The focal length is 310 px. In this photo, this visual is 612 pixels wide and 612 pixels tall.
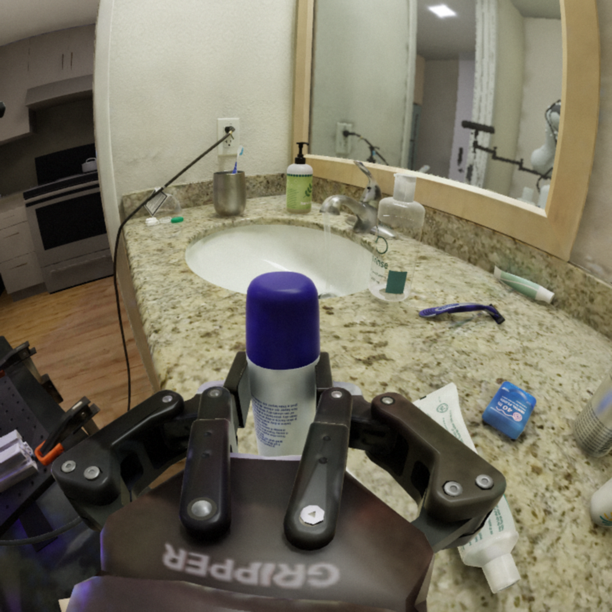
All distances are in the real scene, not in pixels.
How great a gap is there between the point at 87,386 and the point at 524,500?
66.54 inches

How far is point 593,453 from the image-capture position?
0.166 m

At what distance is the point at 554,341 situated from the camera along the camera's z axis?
0.320m

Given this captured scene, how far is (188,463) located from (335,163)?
824 millimetres

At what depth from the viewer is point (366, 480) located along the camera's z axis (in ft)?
0.602

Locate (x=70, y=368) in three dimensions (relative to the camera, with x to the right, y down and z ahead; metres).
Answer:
(-1.297, 0.345, 1.333)

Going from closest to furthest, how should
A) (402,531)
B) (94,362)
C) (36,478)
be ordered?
(402,531), (36,478), (94,362)

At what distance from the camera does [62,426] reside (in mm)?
270

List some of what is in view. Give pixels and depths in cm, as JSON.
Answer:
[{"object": "faucet", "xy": [368, 213], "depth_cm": 63.3}, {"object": "green soap pump bottle", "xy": [296, 198], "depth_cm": 73.8}, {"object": "grey metal cup", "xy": [231, 198], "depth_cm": 70.0}, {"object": "clear bottle", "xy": [396, 282], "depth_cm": 37.4}, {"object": "purple razor", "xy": [440, 310], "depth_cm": 35.8}, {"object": "green tube", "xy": [523, 284], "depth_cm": 42.1}]

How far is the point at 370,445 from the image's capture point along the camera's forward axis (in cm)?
10.6

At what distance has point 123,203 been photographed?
733 mm

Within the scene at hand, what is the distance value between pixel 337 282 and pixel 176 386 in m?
0.529

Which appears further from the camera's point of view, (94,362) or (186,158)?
(94,362)

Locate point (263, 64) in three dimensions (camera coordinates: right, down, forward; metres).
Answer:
(-0.132, -0.749, 0.746)

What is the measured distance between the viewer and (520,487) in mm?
163

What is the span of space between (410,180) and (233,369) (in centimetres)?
30.0

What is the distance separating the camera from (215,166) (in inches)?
33.12

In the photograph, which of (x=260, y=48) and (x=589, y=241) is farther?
(x=260, y=48)
